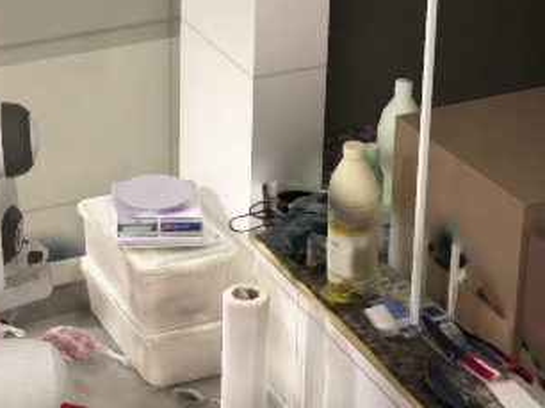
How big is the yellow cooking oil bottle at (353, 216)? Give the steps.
Real size ≈ 24.0 cm
Opposite edges: (353, 158), (353, 300)
Size in the image = 300 - 158 = 142 px
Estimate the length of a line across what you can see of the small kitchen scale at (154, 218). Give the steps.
Real size ≈ 15.6 cm
Opposite edges: (112, 210), (201, 210)
Size in the image = 201 - 112 = 89 px
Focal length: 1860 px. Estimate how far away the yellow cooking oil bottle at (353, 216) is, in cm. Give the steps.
Distance = focal length * real size / size in the image = 1860 * 24.0 / 142 = 314.4 cm
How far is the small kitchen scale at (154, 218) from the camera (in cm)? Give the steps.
Distance = focal length * real size / size in the image = 1860 * 15.6 / 89 = 326.0 cm
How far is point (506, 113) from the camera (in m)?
3.03
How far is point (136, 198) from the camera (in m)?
3.30
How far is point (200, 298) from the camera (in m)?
3.22
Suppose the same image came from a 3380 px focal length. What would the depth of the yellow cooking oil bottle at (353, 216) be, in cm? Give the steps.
Distance = focal length * real size / size in the image = 3380 * 24.0 / 142 = 571.3 cm
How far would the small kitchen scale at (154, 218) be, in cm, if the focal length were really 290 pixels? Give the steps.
Distance = focal length * real size / size in the image = 290 * 15.6 / 89 = 50.8 cm
